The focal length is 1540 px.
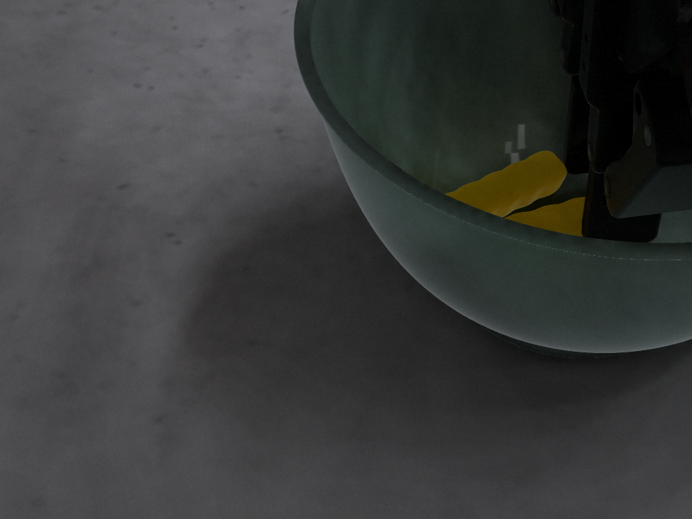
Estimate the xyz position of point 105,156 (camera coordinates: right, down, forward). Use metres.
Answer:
(-0.078, -0.034, 0.499)

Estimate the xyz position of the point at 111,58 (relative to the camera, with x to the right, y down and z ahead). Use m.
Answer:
(-0.082, -0.070, 0.535)

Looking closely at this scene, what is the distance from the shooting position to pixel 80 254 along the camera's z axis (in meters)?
0.468

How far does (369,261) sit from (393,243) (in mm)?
66

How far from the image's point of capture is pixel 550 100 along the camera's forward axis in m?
0.492

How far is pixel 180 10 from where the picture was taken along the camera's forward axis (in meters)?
0.555

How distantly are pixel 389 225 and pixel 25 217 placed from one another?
5.51 inches

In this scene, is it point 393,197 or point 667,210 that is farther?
point 667,210

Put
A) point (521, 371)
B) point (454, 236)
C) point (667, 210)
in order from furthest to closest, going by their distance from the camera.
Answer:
1. point (521, 371)
2. point (667, 210)
3. point (454, 236)

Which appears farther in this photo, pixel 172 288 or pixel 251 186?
pixel 251 186

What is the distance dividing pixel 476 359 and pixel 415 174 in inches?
2.46

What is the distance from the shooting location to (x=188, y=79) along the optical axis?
528mm

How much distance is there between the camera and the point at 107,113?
514 mm

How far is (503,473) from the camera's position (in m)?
0.414

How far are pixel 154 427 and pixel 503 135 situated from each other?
0.488 ft

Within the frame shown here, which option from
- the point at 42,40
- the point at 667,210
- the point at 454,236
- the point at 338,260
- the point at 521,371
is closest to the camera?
the point at 454,236

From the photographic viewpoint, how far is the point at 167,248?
1.543ft

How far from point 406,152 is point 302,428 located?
0.096 meters

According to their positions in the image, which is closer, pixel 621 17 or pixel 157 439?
pixel 621 17

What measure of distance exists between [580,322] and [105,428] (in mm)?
133

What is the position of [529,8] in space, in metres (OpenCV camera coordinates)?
(0.058, -0.079, 0.484)

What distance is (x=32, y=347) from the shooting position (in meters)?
0.441

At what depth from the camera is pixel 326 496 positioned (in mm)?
407
